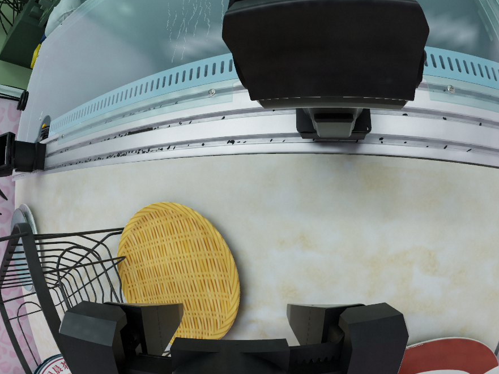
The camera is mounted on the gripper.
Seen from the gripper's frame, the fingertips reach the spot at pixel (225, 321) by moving 1.1 cm to the left, 3.6 cm down and 4.6 cm forward.
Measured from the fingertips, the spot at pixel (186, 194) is 14.0 cm away.
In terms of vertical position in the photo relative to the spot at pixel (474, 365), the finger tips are further up.
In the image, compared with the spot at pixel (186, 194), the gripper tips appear lower.
